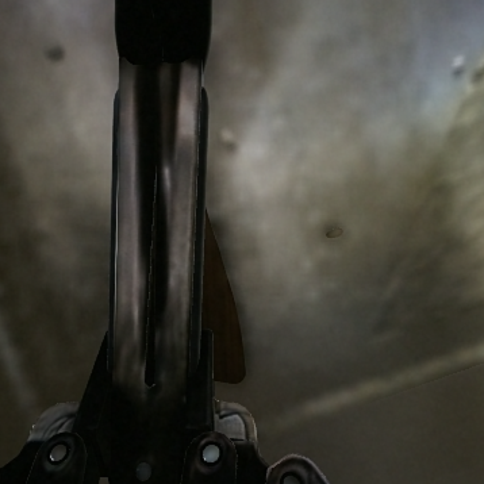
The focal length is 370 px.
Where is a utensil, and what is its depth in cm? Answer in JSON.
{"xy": [165, 88], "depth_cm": 12.3}
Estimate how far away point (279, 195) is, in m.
0.20
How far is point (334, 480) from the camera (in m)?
0.17
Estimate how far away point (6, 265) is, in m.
0.20
